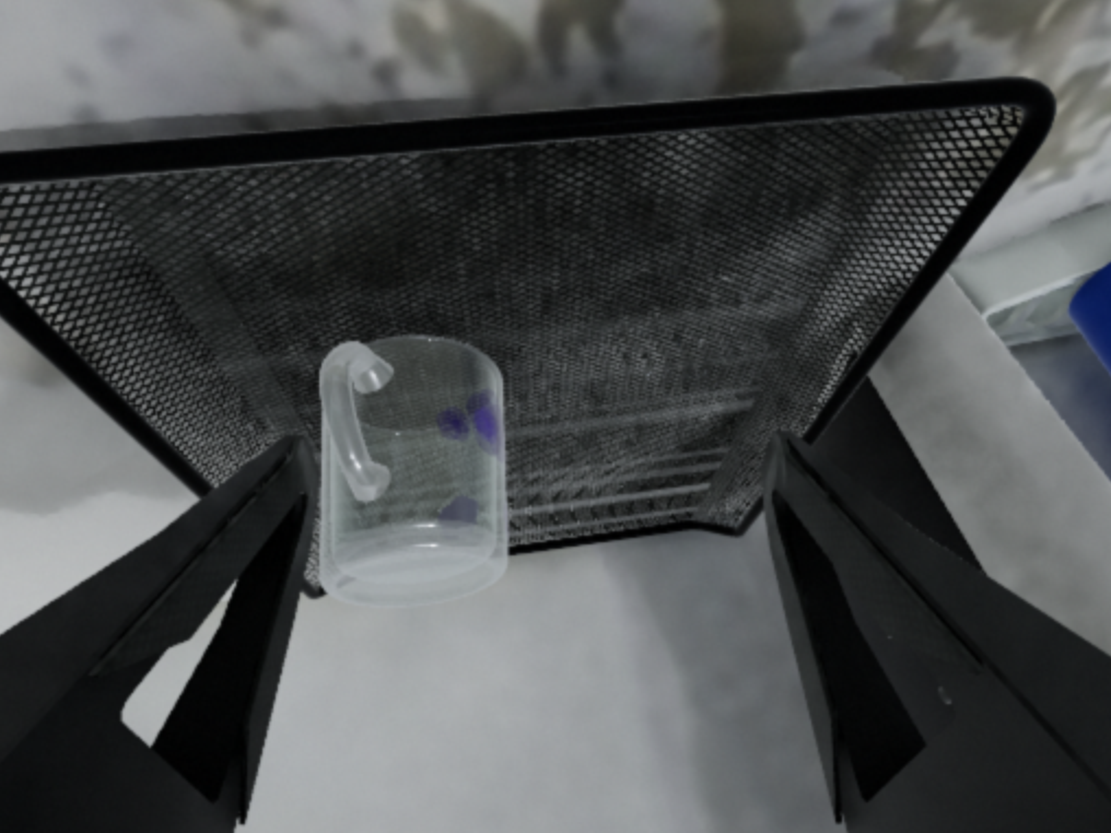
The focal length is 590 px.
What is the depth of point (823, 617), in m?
0.108
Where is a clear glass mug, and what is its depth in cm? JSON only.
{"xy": [396, 477], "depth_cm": 18.8}
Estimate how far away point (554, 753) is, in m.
0.370
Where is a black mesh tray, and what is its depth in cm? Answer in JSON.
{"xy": [217, 320], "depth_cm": 20.2}
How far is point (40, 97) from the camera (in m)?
0.143
